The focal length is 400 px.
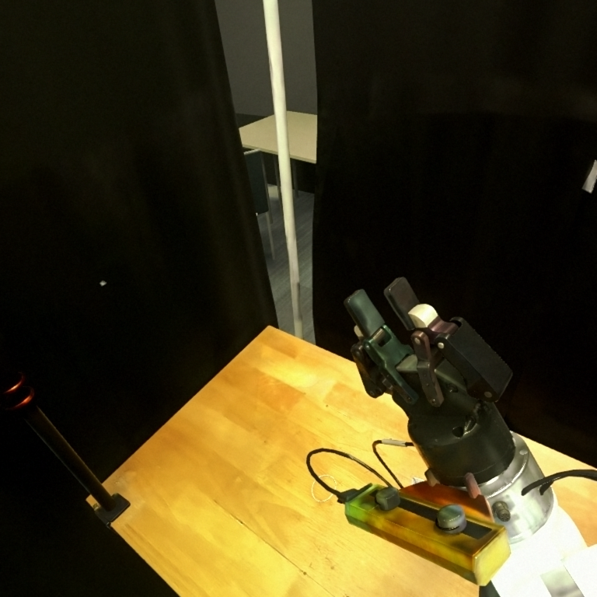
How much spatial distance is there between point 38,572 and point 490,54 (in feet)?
4.26

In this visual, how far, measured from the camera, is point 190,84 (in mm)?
799

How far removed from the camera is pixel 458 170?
84.7 centimetres

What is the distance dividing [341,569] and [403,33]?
3.104ft

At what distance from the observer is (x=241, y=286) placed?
1.13 m

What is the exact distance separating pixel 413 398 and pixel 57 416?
0.70 meters

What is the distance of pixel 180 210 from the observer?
0.85 m

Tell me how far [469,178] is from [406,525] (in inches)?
29.18

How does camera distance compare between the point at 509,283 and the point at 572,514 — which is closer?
the point at 572,514

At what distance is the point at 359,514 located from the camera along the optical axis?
344 mm

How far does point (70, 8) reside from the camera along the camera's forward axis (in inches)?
22.63

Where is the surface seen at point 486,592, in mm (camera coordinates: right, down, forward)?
(149, 233, 319)

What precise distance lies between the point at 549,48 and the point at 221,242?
2.406 feet

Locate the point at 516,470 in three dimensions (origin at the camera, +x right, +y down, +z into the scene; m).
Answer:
(0.172, 0.136, 0.318)

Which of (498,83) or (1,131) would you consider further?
(498,83)

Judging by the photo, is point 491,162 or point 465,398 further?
point 491,162

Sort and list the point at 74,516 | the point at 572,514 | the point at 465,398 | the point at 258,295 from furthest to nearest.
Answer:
the point at 258,295
the point at 74,516
the point at 572,514
the point at 465,398

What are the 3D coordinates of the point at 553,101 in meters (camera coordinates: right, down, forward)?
(0.422, -0.326, 0.665)

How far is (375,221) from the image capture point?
1045 millimetres

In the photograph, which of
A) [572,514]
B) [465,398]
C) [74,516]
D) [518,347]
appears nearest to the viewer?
[465,398]

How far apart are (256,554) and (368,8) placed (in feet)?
3.21

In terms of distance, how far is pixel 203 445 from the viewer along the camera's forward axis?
0.88 meters

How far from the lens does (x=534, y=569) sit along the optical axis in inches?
12.09
